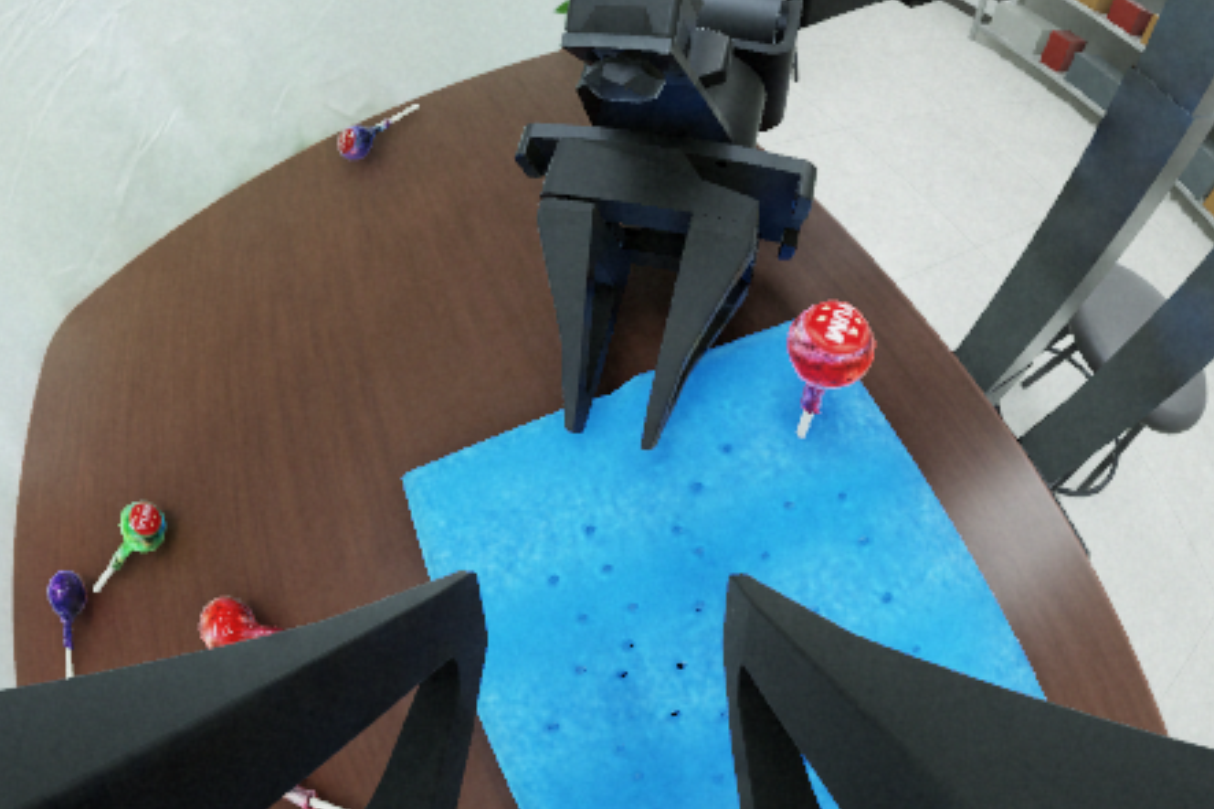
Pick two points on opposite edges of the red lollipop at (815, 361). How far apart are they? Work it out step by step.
True span ~ 2.1 cm
Edge pixels: (789, 336), (841, 386)
Apparent span = sqrt((841 - 789)**2 + (386 - 336)**2) = 72 px
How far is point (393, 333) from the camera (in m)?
0.249
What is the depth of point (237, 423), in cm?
23.0
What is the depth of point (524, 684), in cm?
16.3
